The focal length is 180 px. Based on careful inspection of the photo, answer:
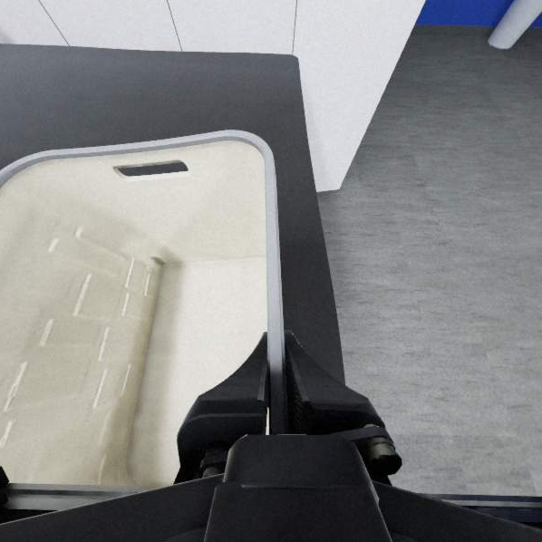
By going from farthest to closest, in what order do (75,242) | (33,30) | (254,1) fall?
1. (33,30)
2. (254,1)
3. (75,242)

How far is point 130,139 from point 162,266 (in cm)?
39.3

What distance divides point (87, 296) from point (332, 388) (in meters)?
0.281

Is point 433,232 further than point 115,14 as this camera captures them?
Yes

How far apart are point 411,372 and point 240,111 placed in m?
1.333

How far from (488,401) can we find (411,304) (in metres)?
0.546

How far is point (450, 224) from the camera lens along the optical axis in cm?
129.7

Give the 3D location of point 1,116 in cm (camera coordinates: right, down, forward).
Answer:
(-72.6, -41.3, 51.1)

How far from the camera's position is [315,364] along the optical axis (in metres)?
0.077

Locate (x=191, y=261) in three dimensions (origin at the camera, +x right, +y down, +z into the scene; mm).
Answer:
(-145, -16, 337)

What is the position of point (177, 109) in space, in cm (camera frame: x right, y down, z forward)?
(-26.3, -45.0, 53.1)

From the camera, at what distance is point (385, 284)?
1124mm

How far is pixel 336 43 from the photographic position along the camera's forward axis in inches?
27.25

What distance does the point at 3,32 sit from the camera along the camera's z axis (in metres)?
0.677

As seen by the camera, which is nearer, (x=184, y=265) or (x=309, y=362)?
(x=309, y=362)

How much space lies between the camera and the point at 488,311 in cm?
106.5

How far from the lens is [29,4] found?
0.611 metres

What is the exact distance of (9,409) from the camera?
0.490ft

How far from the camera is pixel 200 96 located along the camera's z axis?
0.555 metres

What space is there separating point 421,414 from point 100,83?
5.892ft

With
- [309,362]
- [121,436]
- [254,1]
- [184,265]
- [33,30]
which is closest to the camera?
[309,362]

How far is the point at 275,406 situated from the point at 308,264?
0.295 metres

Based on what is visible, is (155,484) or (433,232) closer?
(155,484)
